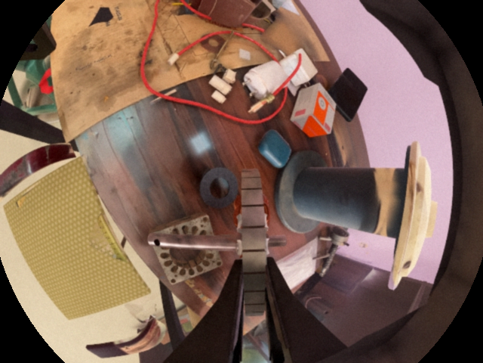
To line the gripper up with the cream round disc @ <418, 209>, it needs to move 143 millimeters to the right.
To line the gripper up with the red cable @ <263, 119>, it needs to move 23 millimeters to the right.
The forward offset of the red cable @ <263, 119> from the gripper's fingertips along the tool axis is 196 millimeters.
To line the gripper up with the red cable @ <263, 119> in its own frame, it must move 55 millimeters up.
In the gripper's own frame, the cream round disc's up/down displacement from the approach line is 24 millimeters up.
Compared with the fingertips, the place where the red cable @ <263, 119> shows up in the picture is higher.
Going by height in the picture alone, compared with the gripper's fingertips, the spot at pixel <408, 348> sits lower.
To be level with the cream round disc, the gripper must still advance 10 millimeters.
